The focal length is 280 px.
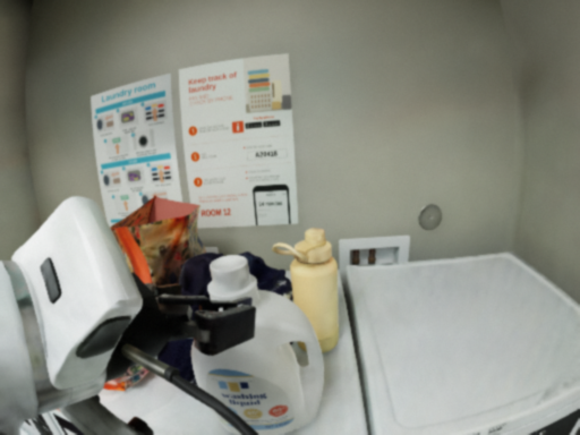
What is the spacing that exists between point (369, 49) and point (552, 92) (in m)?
0.692

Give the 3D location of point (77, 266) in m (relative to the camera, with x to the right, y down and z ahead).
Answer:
(-0.087, 0.020, 0.092)

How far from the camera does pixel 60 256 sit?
0.094 meters

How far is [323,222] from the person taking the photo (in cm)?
102.7

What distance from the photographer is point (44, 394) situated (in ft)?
0.248

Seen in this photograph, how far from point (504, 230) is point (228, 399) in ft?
4.112

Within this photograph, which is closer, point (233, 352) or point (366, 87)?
point (233, 352)

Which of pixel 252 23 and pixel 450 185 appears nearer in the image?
pixel 252 23

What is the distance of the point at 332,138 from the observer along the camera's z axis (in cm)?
93.9

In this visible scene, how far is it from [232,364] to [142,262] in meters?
0.266

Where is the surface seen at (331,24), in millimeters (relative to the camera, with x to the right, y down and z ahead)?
(144, -673, 818)

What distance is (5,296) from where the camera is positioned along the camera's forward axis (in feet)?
0.243

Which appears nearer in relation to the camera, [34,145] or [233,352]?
[233,352]

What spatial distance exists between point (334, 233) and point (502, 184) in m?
0.757

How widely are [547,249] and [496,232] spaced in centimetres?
28.6

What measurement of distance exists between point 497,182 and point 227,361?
1.179m

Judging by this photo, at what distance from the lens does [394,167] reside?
0.955 m

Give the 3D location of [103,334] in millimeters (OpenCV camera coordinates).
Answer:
(-80, 50, 95)

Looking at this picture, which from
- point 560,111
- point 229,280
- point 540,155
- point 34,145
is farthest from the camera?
point 34,145

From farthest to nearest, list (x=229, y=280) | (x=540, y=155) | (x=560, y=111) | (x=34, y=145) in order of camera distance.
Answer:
1. (x=34, y=145)
2. (x=540, y=155)
3. (x=560, y=111)
4. (x=229, y=280)

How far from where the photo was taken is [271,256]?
3.526 ft

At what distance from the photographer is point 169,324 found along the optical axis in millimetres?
175

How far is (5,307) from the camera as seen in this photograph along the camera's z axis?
0.234 ft
